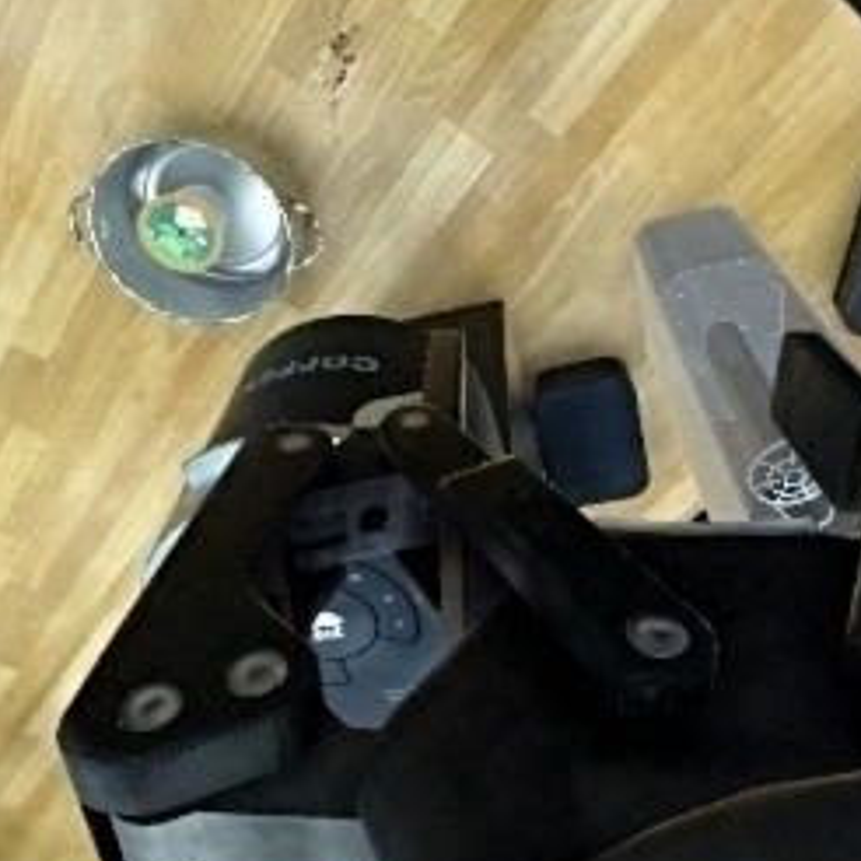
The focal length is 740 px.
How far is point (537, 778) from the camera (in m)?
0.067
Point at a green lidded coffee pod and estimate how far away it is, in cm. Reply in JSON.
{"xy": [169, 229], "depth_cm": 45.6}
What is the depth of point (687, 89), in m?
0.458
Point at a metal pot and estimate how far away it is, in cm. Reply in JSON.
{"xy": [110, 201], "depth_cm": 46.0}
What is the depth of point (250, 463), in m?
0.109
